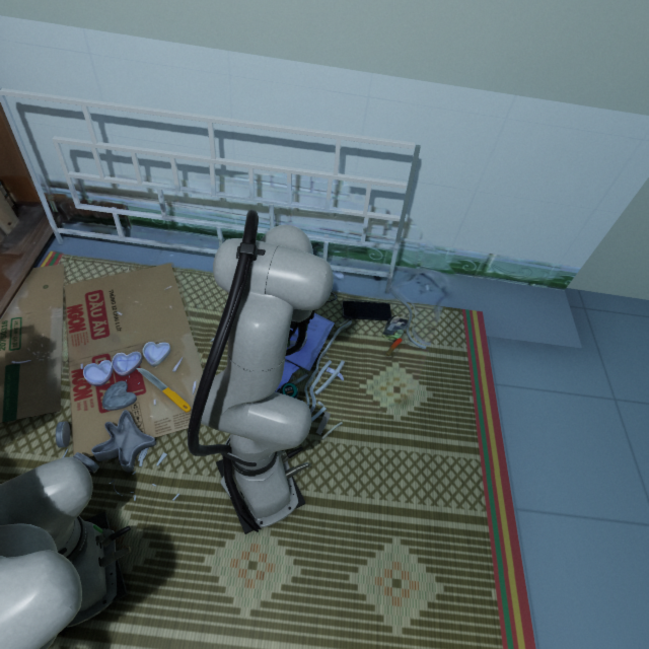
Input: Which has more distance from the camera: point (234, 446) or the flattened brown cardboard sheet at (138, 319)?
Output: flattened brown cardboard sheet at (138, 319)
Input: How far does the grey heart shaped slab at (121, 398) lie from the point of view of this shot (feet)? Just the number.
Output: 4.5
Input: Distance from camera: which is greater, the black smartphone at (375, 308) or the yellow handled knife at (178, 400)?
Output: black smartphone
Input: Depth check: is the grey star shaped mold at (122, 439) in front of point (268, 280) from the camera's point of view?
Output: No.
Input: Roughly how far is the yellow handled knife at (178, 400) from the black smartphone at (375, 308) in the actual scene (feet)? Just the number.
Output: 2.4
Input: Seen from the camera, which is farther off, point (112, 292) or point (304, 420)?
Output: point (112, 292)
Input: Work out how far point (143, 453) is from the camera's viewpoint. [feet] Just the number.
Output: 4.3
